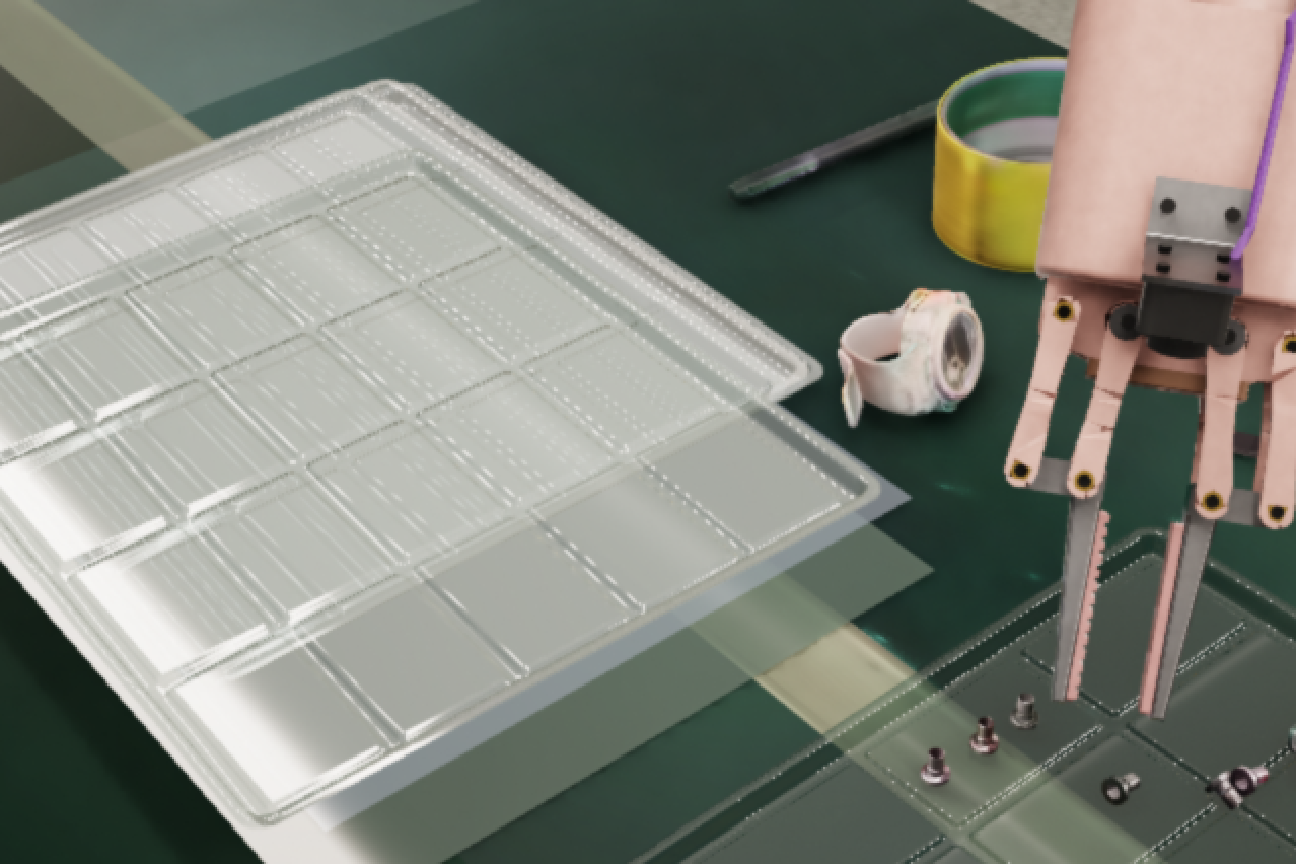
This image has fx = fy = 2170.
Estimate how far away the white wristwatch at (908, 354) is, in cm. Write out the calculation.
Physical size ≈ 5.6 cm
Edge pixels: (842, 366), (983, 342)
Size in pixels = sqrt((983 - 842)^2 + (366 - 342)^2) = 143 px
Distance = focal length * physical size / size in pixels = 2170 * 5.6 / 143 = 85.0 cm
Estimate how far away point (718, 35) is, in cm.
106.0
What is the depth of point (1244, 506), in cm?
62.5
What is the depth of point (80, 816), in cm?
68.8
